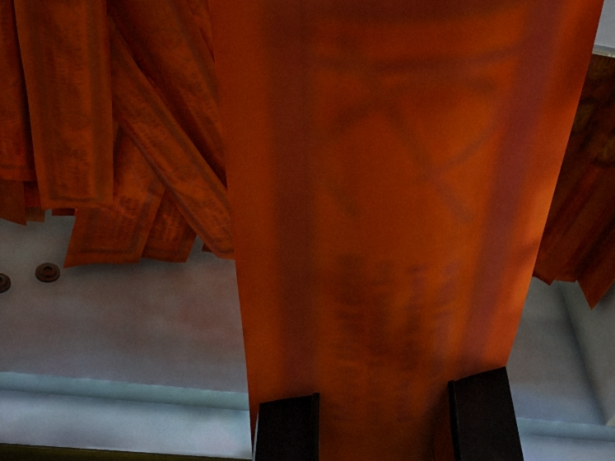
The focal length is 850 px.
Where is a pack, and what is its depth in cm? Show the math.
Location: (66, 118)
Edges: (28, 99), (111, 93)
Size in the image = sqrt((111 - 28)^2 + (99 - 93)^2) = 83 px
Real size: about 3.0 cm
Distance = focal length * real size / size in the image = 850 * 3.0 / 83 = 30.7 cm
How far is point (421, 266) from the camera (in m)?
0.08
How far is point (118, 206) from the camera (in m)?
0.36
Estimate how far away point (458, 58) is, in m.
0.06
